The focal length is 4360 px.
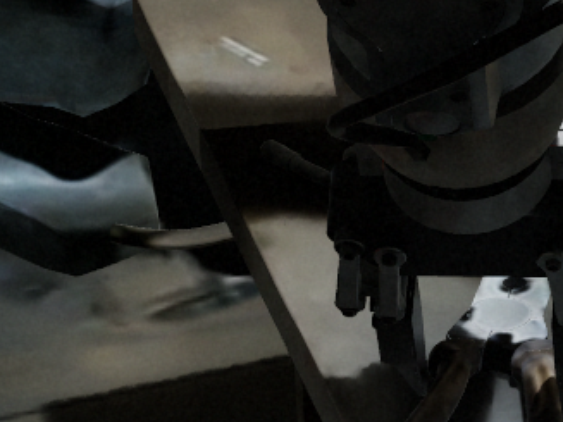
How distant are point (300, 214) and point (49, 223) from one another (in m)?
0.38

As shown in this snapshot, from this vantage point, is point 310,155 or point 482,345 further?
point 310,155

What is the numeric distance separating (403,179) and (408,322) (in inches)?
4.11

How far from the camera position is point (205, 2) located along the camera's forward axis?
5.684 ft

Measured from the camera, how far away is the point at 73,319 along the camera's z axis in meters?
1.96

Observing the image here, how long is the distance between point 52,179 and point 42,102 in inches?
1.39

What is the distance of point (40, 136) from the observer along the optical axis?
77.82 inches

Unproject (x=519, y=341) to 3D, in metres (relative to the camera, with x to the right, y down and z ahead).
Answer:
(0.081, 0.045, 1.489)

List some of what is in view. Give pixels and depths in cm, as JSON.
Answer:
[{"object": "brown handled pliers", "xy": [527, 353], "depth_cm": 148.0}]

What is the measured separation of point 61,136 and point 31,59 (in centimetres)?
4.9

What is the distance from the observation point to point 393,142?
1270 millimetres

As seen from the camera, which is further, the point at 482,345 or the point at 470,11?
the point at 482,345

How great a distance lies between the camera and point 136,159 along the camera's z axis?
78.12 inches

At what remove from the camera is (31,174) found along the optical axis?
1964 mm

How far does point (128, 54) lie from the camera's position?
194.3 cm

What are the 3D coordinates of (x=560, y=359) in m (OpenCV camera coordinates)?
(0.092, 0.049, 1.438)

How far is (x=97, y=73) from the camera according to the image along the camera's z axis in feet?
6.35
